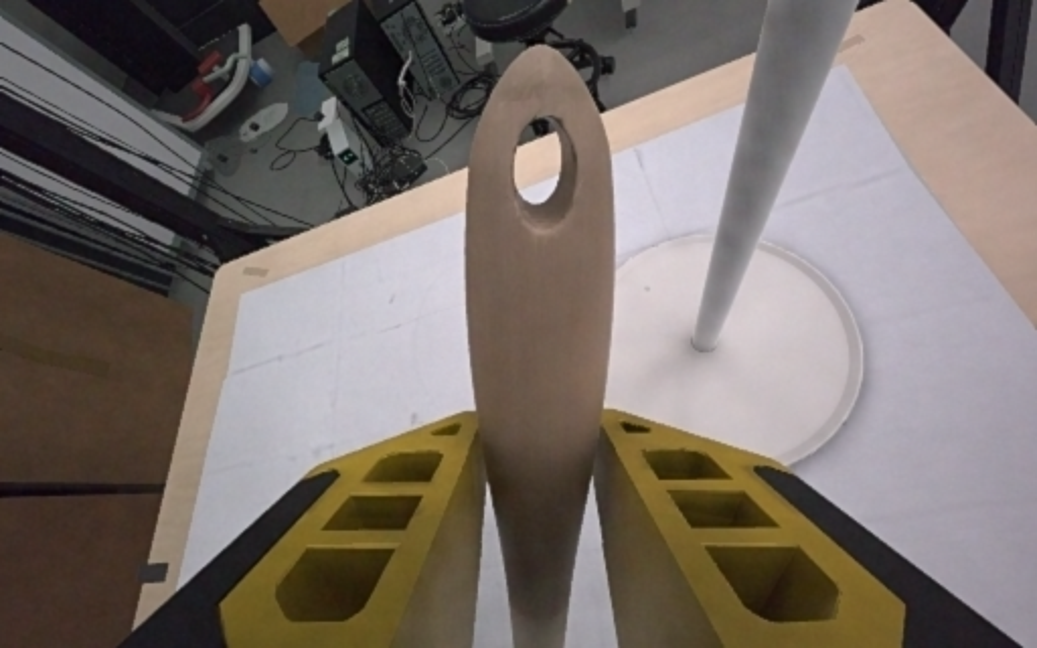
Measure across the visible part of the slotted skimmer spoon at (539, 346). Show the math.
True span ≈ 2.4 cm
Edge pixels: (468, 346), (611, 346)
Apparent span = 611 − 468 = 143 px
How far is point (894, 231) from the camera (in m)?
0.321
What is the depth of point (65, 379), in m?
1.265
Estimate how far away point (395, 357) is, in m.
0.451
